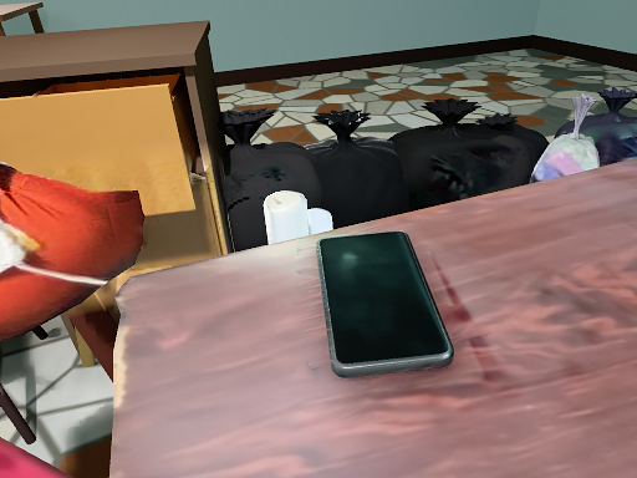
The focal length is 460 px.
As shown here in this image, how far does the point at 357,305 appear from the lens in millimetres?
316

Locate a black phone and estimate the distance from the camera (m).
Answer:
[368,276], 0.343 m

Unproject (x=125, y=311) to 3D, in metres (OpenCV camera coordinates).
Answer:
(-0.144, 0.054, 0.341)

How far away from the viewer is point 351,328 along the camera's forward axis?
0.298m

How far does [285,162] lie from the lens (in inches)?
54.20

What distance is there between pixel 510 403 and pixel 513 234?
0.186m

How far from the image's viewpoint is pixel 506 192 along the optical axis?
0.470m

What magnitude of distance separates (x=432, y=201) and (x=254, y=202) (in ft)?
1.950

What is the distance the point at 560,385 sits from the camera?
263 millimetres

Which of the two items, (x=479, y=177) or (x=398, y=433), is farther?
(x=479, y=177)

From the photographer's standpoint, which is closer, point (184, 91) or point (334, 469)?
point (334, 469)

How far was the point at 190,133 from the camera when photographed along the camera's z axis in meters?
1.140

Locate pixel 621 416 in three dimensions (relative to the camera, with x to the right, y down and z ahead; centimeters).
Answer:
(16.2, 9.5, 24.4)

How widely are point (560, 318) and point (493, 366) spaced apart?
0.071m

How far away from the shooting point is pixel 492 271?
0.358 m

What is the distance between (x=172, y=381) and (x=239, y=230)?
104.8cm

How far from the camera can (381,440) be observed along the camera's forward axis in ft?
0.788

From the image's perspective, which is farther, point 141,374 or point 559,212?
point 559,212
